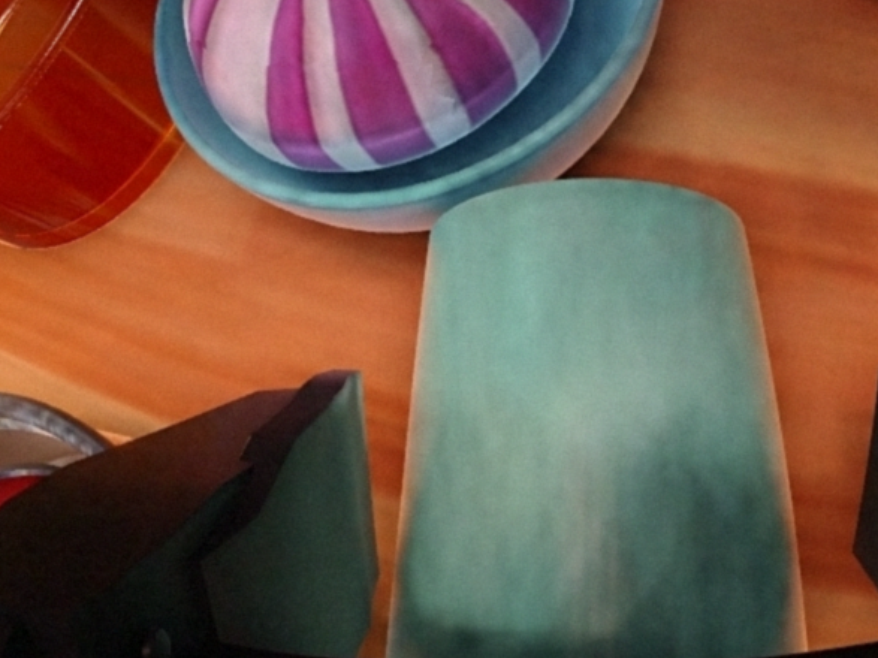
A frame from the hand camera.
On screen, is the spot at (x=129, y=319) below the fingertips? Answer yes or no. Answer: No.
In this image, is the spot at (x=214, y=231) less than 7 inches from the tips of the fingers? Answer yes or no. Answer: Yes.
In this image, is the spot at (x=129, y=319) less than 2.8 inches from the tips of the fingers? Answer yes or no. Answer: No.
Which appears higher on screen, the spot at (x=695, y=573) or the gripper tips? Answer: The gripper tips.
